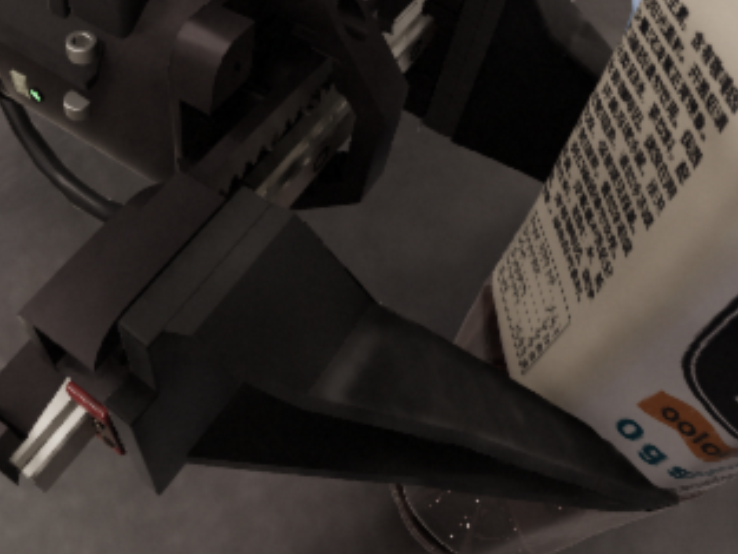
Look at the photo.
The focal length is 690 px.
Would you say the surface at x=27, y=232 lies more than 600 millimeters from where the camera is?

no

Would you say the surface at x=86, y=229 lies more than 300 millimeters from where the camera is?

no

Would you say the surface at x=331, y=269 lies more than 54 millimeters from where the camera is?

yes

